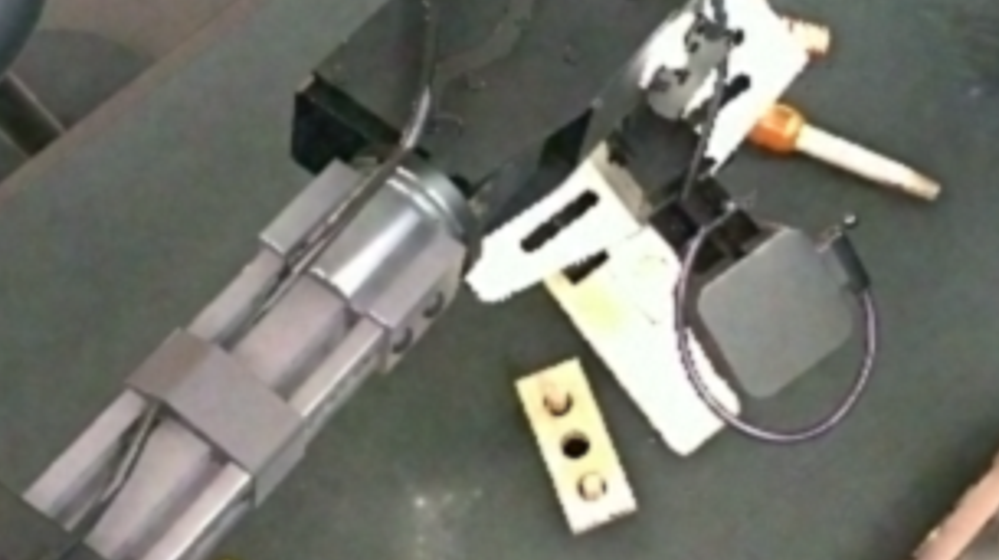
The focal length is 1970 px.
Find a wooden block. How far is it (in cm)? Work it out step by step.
Pixel: (558, 427)
Edges: (546, 370), (604, 516)
Size in the image = sqrt((604 - 546)**2 + (516 - 370)**2) = 157 px
Actual size ~ 6.9 cm
Depth = focal length * actual size / size in the image = 1970 * 6.9 / 157 = 86.6 cm
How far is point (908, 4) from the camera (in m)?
0.91
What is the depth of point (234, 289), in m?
0.52
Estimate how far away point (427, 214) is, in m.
0.54
